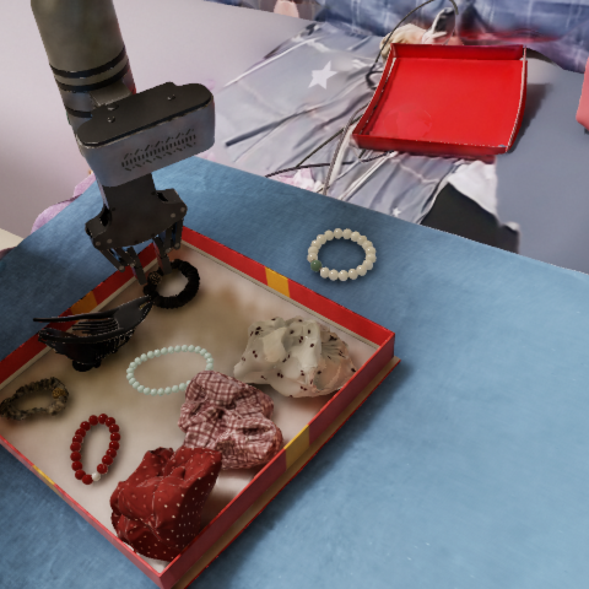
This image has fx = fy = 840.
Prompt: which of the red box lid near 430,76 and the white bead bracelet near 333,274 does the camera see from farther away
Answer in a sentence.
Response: For the red box lid near 430,76 versus the white bead bracelet near 333,274, the deeper object is the red box lid.

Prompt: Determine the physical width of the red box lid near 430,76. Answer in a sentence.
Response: The real width of the red box lid near 430,76 is roughly 26.6 cm.

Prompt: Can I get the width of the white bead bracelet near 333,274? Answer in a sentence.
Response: The real-world width of the white bead bracelet near 333,274 is close to 6.6 cm.

